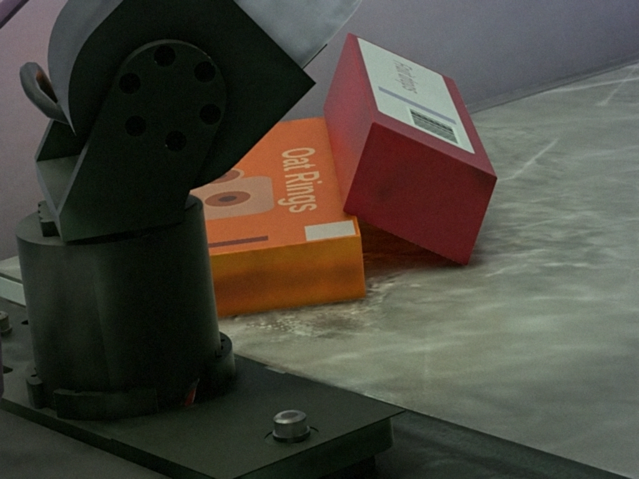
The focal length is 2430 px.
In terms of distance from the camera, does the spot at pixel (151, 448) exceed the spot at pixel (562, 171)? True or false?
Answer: False
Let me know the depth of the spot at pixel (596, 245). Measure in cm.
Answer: 98.7 centimeters
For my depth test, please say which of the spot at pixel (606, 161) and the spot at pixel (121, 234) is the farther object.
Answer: The spot at pixel (606, 161)
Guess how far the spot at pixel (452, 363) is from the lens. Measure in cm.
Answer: 87.1 centimeters
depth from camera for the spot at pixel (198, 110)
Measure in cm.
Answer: 75.0 centimeters
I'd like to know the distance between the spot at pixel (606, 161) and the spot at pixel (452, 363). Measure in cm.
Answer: 26.2 centimeters
